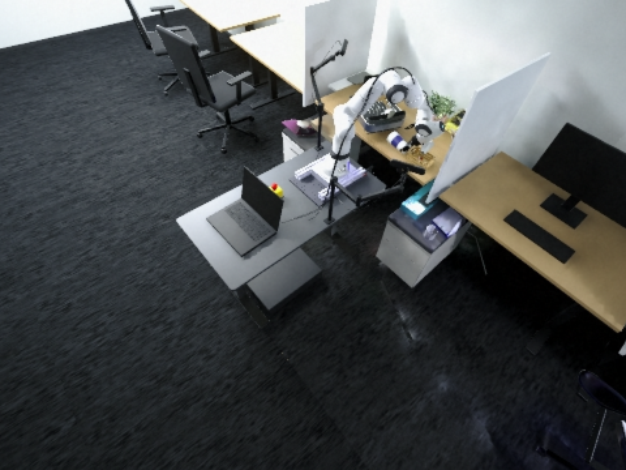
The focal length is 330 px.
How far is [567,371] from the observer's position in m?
2.201

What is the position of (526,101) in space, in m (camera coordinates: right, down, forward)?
(1.416, -0.889, 2.152)

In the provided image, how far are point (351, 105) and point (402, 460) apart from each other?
2030 millimetres

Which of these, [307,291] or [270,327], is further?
[307,291]

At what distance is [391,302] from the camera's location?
247.3 centimetres

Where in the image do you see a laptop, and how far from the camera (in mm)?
(240, 233), 1916 mm

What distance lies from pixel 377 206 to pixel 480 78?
4.137 ft

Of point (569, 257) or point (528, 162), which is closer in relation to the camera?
point (569, 257)

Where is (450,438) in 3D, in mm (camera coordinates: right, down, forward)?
(825, 1215, 1962)

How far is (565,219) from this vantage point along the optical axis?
1.993 meters

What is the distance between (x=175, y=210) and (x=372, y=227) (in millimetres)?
1713

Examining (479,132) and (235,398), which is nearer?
(479,132)

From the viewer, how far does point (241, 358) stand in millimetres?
2212

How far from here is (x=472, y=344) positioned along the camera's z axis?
2299 millimetres

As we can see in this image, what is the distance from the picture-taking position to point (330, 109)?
2613mm

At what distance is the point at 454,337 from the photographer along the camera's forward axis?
2324 mm

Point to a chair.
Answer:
(185,64)

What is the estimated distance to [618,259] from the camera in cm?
184.5

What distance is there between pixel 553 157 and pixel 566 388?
4.969 feet
